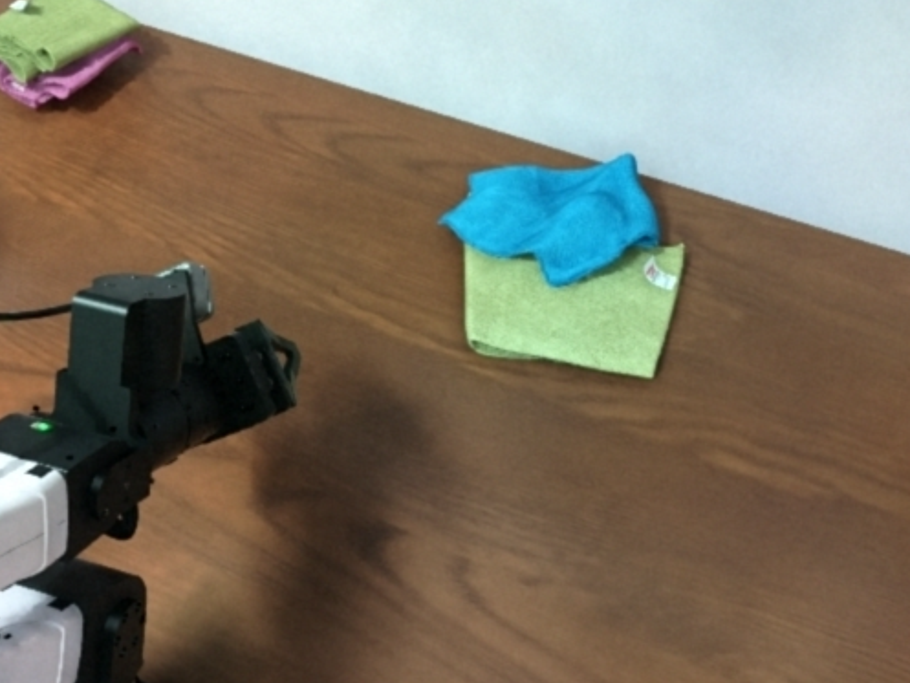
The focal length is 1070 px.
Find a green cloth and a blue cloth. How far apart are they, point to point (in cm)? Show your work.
Green cloth: at (606, 308), depth ≈ 101.8 cm
Blue cloth: at (585, 222), depth ≈ 106.1 cm
Difference in the image plane ≈ 8.7 cm
Depth difference = 106.1 − 101.8 = 4.3 cm
Straight-line distance = √(difference in the image plane² + depth difference²) = √(8.7² + 4.3²) = 9.7 cm
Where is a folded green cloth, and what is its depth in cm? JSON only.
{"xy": [26, 41], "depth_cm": 123.4}
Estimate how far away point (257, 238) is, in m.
1.11
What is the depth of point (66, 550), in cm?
57.7
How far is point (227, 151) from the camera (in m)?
1.22
